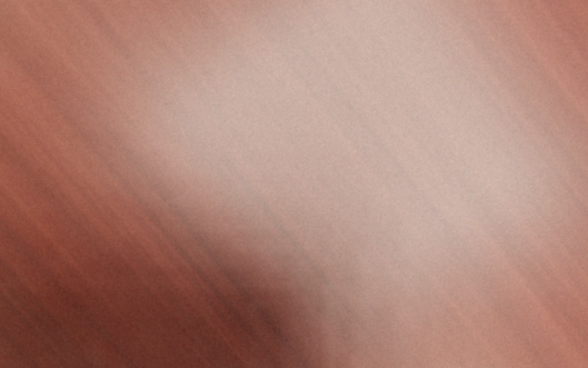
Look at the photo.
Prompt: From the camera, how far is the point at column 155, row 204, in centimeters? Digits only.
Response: 21.1

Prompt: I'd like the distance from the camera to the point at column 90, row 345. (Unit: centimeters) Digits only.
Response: 21.4

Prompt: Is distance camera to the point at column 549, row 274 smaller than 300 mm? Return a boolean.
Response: true

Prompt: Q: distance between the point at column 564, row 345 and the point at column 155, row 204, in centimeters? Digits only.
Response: 12.5

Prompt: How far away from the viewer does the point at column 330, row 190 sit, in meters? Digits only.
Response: 0.213

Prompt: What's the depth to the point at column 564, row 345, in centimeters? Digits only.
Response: 22.1

